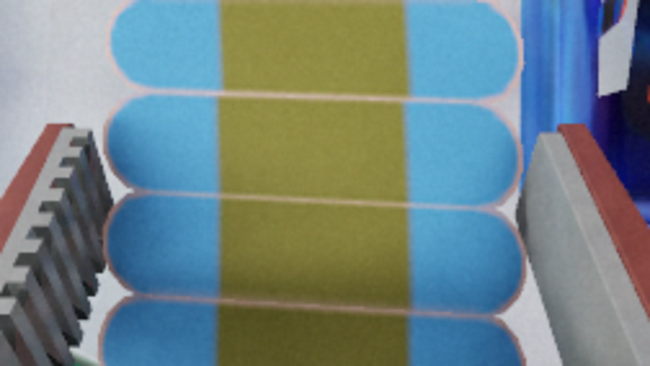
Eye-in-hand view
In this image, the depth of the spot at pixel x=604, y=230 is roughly 75 mm.
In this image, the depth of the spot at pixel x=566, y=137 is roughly 87 mm.
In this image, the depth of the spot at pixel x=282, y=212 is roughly 92 mm.
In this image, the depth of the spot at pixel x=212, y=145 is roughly 92 mm.
